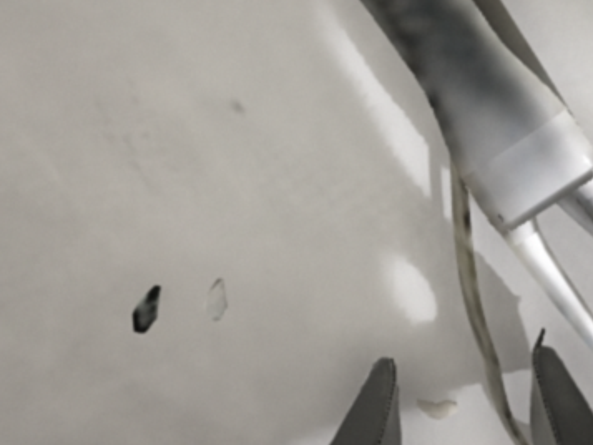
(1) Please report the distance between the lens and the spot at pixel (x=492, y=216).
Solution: about 2.7 in
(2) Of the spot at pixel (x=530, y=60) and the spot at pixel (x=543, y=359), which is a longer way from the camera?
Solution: the spot at pixel (x=543, y=359)
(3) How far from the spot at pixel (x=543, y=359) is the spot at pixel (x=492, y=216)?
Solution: about 1.4 in
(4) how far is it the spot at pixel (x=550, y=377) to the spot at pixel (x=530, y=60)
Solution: about 2.1 in
